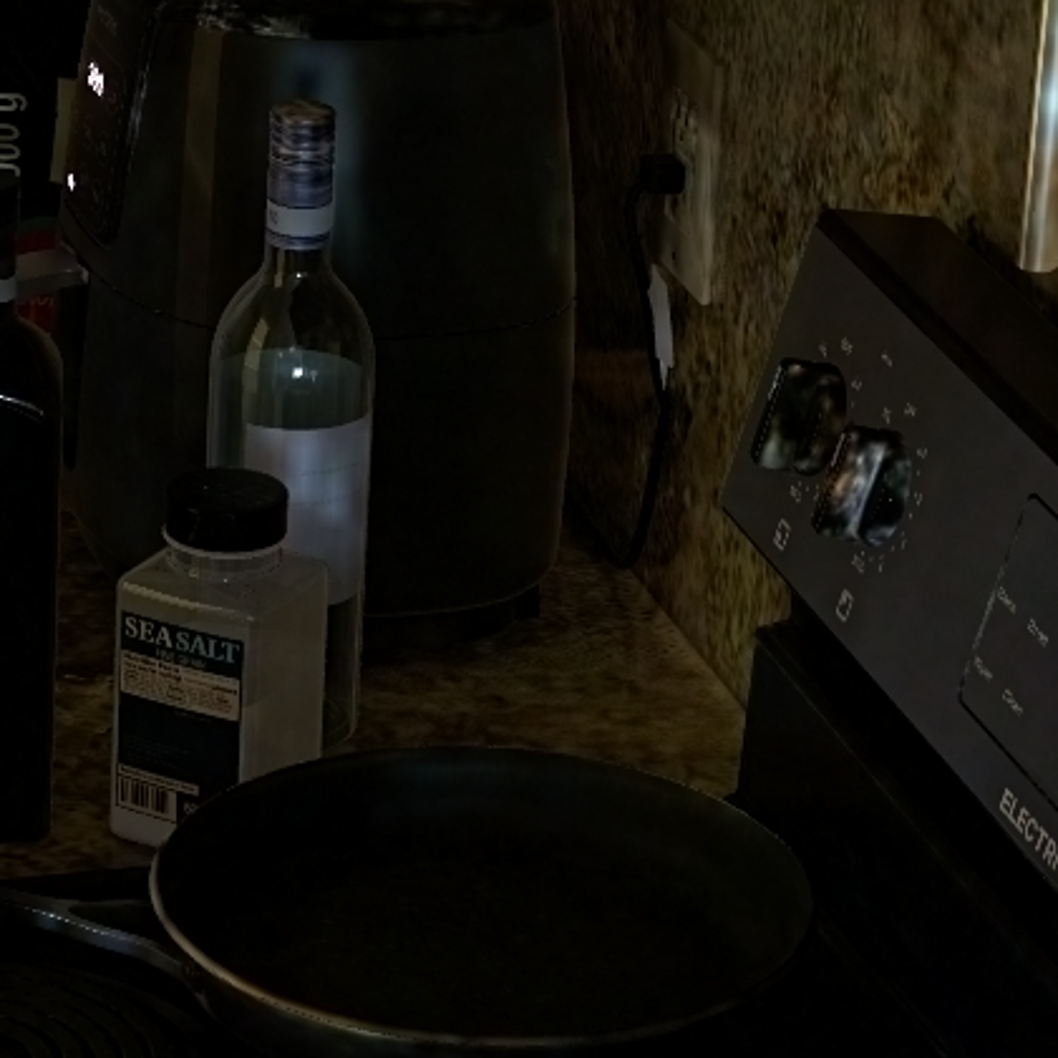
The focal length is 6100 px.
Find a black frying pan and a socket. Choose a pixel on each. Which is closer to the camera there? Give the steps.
Black frying pan: pixel (270, 920), depth ≈ 255.5 cm
Socket: pixel (691, 61), depth ≈ 293.1 cm
Comparison: 255.5 < 293.1
Closer to the camera: black frying pan
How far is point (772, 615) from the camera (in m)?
2.90
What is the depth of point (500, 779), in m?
2.63
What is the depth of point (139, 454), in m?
2.93
